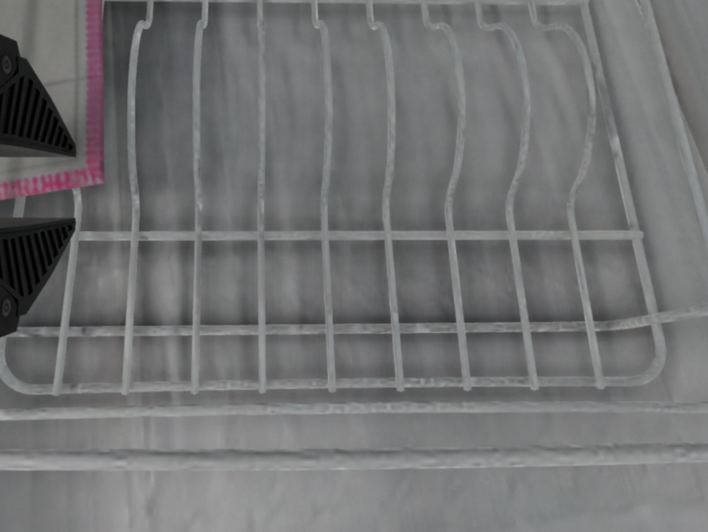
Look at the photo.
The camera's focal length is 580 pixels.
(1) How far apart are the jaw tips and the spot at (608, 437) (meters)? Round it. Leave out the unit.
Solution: 0.26
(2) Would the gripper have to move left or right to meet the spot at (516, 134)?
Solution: right
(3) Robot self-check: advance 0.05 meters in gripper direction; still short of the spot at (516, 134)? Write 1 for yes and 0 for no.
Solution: 1
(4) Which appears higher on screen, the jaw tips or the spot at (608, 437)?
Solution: the jaw tips
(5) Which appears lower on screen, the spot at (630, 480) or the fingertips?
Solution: the spot at (630, 480)
